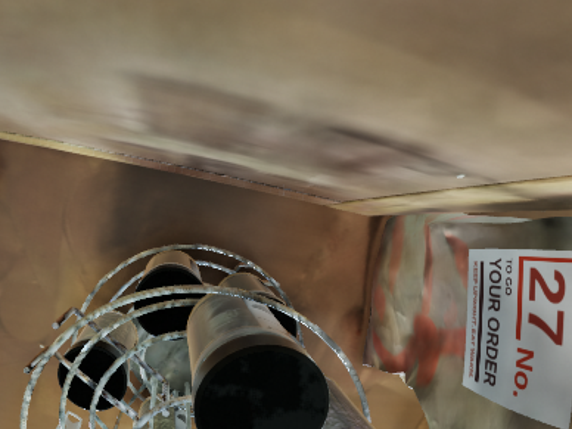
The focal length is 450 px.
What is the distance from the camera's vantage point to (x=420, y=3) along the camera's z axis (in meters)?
0.064

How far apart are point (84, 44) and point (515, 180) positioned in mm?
154

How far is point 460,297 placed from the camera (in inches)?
10.06

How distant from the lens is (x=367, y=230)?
15.39 inches

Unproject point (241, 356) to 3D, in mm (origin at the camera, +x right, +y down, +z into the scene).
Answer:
(-14, 43, 130)

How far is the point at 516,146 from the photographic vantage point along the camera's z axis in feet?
0.390

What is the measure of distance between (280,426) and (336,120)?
0.100 m

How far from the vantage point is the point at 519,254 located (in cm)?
17.3

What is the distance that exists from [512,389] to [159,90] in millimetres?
183

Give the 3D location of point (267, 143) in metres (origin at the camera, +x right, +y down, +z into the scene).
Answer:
(-0.008, -0.030, 0.189)

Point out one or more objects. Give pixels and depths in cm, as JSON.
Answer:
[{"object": "brown paper bag", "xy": [540, 356], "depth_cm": 15.4}, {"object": "silver wire stand", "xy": [161, 357], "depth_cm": 34.4}]

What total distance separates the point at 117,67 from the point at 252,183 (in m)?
0.207

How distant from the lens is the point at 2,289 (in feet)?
1.040

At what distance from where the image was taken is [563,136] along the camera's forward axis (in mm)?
100

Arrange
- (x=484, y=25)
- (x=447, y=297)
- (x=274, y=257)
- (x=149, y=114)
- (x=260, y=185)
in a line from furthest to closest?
(x=274, y=257)
(x=260, y=185)
(x=447, y=297)
(x=149, y=114)
(x=484, y=25)

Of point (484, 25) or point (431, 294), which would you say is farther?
point (431, 294)

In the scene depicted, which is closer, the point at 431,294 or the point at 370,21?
the point at 370,21

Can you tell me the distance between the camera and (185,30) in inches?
3.53
